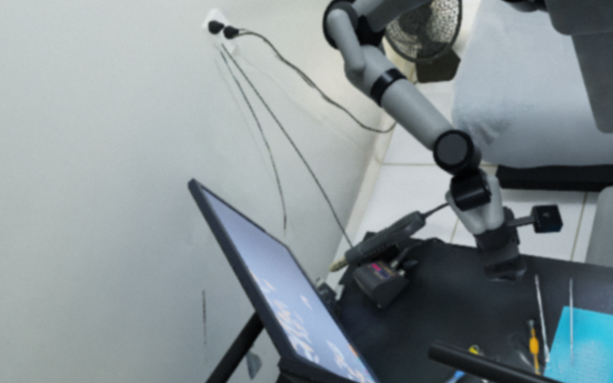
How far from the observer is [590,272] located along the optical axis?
1.09 metres

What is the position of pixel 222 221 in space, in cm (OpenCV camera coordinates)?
(-13.8, 5.3, 109.2)

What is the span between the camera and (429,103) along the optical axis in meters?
0.97

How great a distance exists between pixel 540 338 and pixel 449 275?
0.24 m

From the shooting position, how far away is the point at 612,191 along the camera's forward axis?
1751 mm

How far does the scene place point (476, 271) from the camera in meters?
1.22

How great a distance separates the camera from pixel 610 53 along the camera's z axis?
0.98m

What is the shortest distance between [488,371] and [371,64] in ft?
1.87

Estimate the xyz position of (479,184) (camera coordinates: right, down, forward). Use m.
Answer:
(0.259, -0.010, 0.920)

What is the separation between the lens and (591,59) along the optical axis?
3.304 feet

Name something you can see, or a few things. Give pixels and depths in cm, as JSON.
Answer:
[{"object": "monitor", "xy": [285, 303], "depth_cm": 99.3}, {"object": "black soldering station", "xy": [382, 286], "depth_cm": 125.4}]

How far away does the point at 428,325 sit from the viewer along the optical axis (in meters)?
1.21

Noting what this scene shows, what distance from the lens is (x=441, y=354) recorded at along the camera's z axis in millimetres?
615
